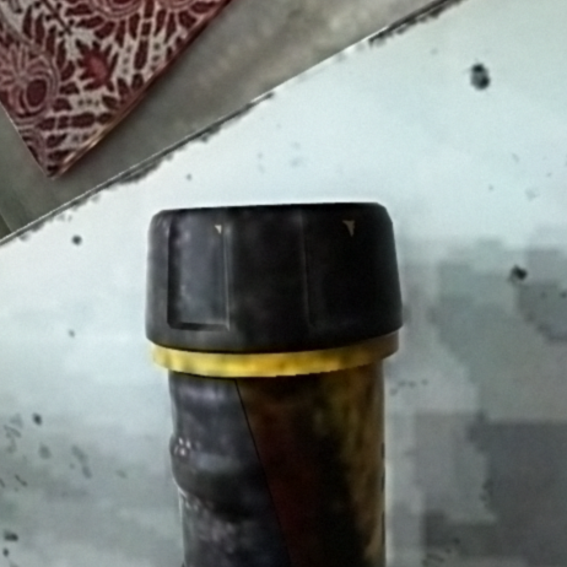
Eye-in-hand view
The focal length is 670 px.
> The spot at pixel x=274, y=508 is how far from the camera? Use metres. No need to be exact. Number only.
0.12
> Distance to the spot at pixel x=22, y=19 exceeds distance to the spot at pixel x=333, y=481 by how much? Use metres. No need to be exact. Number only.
0.23
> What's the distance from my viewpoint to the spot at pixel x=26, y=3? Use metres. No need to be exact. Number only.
0.35
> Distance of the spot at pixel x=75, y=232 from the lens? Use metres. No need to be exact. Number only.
0.19
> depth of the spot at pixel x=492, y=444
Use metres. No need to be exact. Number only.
0.17
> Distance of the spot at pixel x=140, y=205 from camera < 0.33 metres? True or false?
True.
